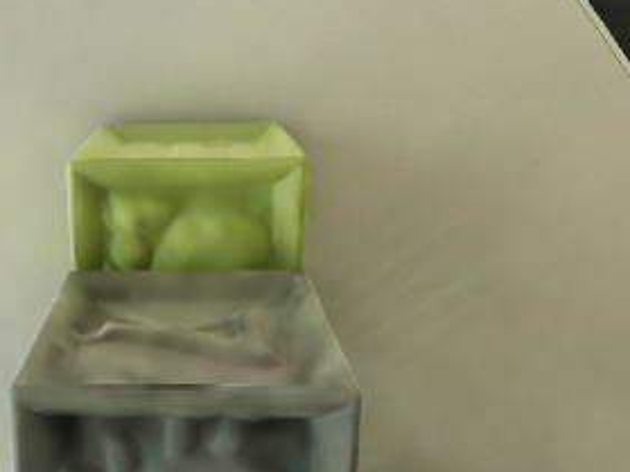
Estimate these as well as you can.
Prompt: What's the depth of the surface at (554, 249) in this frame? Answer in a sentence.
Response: Looking through the camera, the surface at (554, 249) is about 23.2 cm away.

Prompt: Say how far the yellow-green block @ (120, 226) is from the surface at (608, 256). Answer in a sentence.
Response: The segment joining the yellow-green block @ (120, 226) and the surface at (608, 256) has a length of 15.9 cm.

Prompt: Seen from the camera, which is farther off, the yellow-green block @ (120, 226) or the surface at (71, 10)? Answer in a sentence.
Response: Between the yellow-green block @ (120, 226) and the surface at (71, 10), the greater distance from the camera belongs to the surface at (71, 10).

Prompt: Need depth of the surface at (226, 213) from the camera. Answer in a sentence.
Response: The surface at (226, 213) lies at roughly 15.5 cm from the camera.

